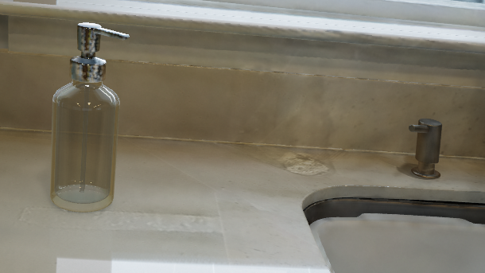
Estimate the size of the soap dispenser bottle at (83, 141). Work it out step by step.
Physical span: about 13.5 cm
Endpoints: (80, 212), (87, 82)
Span in pixels = sqrt((87 - 80)^2 + (212 - 82)^2) = 130 px
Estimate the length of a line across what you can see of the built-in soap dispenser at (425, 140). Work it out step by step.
Physical span: about 5.7 cm
Endpoints: (425, 118), (425, 162)
Span in pixels = 162 - 118 = 44 px
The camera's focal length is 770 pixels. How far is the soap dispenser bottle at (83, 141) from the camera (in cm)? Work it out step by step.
Distance = focal length * physical span / span in pixels = 770 * 13.5 / 130 = 80.0 cm
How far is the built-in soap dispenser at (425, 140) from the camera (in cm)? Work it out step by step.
Distance = focal length * physical span / span in pixels = 770 * 5.7 / 44 = 99.8 cm
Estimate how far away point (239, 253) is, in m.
0.76
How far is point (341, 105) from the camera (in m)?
1.05
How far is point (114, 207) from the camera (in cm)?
82.7
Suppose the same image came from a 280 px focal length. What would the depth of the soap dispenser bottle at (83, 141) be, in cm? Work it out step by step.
Distance = focal length * physical span / span in pixels = 280 * 13.5 / 130 = 29.1 cm
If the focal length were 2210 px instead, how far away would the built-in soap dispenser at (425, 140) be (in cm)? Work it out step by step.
Distance = focal length * physical span / span in pixels = 2210 * 5.7 / 44 = 286.3 cm
